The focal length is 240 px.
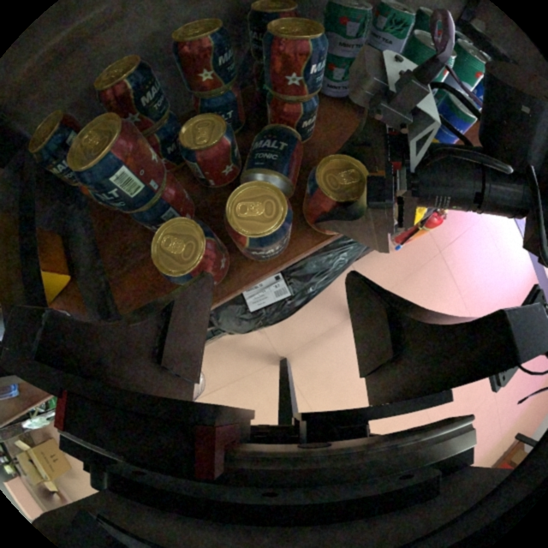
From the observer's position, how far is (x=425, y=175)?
0.142 metres

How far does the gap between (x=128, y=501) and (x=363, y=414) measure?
0.071 metres

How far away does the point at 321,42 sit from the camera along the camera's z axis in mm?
144

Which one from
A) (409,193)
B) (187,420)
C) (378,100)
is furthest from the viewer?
(409,193)

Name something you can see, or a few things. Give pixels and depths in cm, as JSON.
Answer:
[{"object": "red blue can", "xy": [105, 144], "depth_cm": 12.6}]

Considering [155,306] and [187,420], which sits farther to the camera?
[155,306]

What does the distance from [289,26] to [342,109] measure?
0.207m

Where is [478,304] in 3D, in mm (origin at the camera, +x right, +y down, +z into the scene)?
(1420, 211, 1238)

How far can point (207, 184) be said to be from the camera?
0.283m

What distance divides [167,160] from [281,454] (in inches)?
13.12

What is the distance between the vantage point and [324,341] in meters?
1.246

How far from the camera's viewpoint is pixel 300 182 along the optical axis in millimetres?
302

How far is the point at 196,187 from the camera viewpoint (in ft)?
1.003

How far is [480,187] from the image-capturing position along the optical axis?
122mm

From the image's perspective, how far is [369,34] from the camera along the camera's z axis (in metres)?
0.231

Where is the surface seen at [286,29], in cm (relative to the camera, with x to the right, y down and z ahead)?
(1.2, -22.9, 14.1)

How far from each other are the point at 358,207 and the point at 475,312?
68.00 inches

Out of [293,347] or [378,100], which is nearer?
[378,100]
